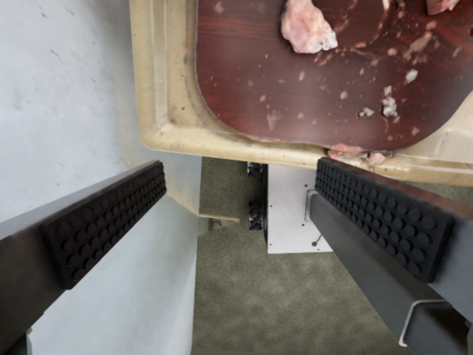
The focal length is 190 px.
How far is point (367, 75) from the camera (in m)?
0.223
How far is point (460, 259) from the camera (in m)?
0.043
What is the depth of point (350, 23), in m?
0.207
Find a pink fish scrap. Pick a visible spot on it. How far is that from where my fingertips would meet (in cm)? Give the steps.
Where the fingertips would meet: at (239, 169), depth ≈ 13.2 cm
Pink fish scrap: at (376, 160), depth ≈ 26.0 cm
Ahead = object depth - fingertip depth = 26.0 - 13.2 = 12.8 cm
Right of the fingertips ≈ 19.4 cm
Down from the fingertips ≈ -1.7 cm
Distance = sqrt(ahead^2 + right^2 + down^2) = sqrt(12.8^2 + 19.4^2 + (-1.7)^2) = 23.3 cm
